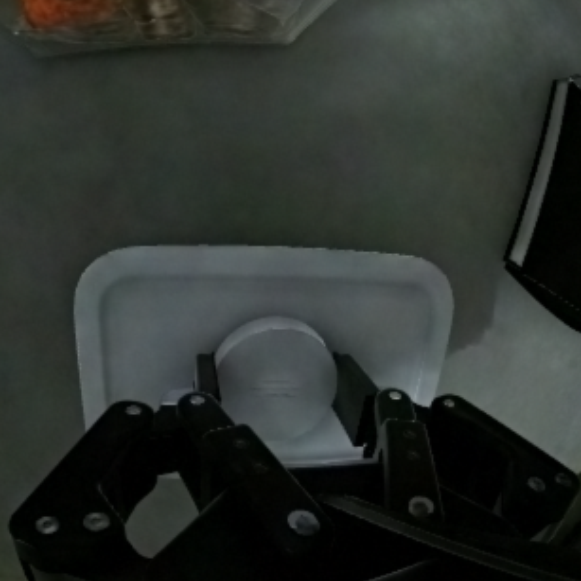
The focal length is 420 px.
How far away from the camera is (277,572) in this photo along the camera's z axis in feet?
0.208

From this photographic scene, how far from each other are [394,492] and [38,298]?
0.202m

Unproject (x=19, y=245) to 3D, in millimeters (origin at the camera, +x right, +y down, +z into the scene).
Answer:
(-141, -27, 188)

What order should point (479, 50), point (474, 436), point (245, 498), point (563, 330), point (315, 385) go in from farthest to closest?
point (563, 330)
point (479, 50)
point (315, 385)
point (474, 436)
point (245, 498)

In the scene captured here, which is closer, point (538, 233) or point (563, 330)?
point (538, 233)

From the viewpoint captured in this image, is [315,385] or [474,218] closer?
[315,385]

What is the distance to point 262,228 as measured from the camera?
21.6 centimetres

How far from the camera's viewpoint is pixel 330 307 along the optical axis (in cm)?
17.0

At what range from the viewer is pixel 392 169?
22.3cm

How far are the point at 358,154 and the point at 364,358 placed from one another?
10.7 centimetres

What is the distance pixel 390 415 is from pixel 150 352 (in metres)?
0.096

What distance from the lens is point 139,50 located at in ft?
0.582

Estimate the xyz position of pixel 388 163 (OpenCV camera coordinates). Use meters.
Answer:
(0.056, -0.068, 0.222)

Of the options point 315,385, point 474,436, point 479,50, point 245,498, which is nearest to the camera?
point 245,498

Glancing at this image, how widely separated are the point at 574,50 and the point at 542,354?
0.735 ft

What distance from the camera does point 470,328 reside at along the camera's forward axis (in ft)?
0.863

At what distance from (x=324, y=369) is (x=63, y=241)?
5.72 inches

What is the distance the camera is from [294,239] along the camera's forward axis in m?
0.221

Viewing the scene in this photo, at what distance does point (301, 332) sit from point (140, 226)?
103 mm

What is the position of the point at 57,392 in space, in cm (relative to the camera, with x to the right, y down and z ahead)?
(-13.5, 6.0, 21.5)

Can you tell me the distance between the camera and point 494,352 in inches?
10.79

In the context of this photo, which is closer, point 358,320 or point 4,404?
point 358,320

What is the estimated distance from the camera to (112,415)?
10.2 centimetres
